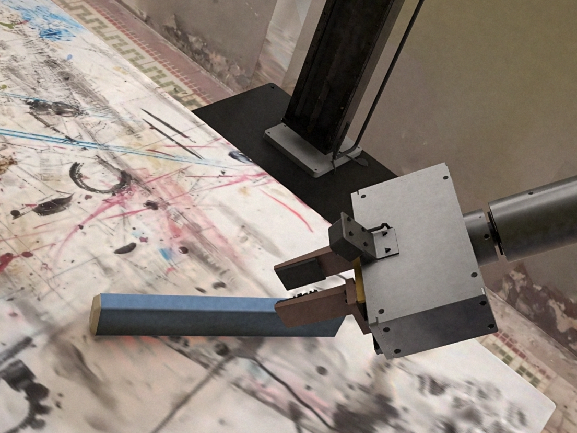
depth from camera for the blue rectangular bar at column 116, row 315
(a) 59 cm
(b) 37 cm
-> a
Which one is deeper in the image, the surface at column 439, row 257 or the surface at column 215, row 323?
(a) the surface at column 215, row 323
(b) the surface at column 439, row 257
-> a
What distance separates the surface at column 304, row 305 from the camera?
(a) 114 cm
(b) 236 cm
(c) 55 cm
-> c
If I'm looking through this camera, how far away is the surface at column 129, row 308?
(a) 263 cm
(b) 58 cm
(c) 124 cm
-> b
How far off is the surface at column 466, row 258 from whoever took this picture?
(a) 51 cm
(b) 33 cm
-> a
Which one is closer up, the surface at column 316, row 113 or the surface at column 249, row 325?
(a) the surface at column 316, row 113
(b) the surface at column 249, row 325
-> b
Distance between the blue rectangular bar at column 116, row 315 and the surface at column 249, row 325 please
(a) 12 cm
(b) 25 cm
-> a
